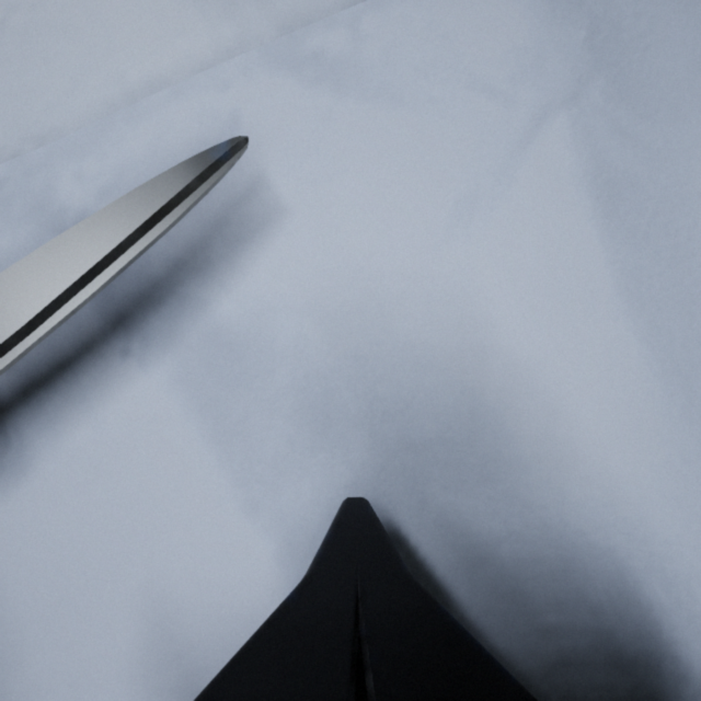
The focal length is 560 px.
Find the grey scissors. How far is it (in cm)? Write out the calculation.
Position in the image: (60, 290)
Opposite edges: (90, 215), (131, 264)
Size in pixels = sqrt((131 - 90)^2 + (264 - 215)^2) = 64 px
Actual size ≈ 1.4 cm
Distance from the camera = focal length * actual size / size in pixels = 560 * 1.4 / 64 = 12.2 cm
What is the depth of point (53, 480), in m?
0.132
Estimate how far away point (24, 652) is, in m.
0.120
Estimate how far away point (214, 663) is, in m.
0.119
